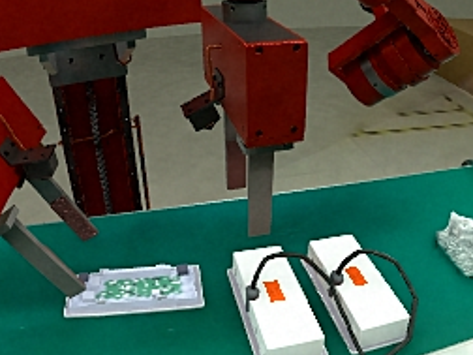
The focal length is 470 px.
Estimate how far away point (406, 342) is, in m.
0.376
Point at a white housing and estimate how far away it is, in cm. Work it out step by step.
Location: (278, 303)
Opposite edges: (248, 314), (304, 295)
Size in the image = sqrt((304 - 248)**2 + (314 - 295)**2) = 59 px
True size ~ 5.4 cm
Distance = focal length * true size / size in the image = 470 * 5.4 / 59 = 43.0 cm
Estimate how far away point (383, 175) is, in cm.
218.7
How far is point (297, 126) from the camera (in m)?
0.328
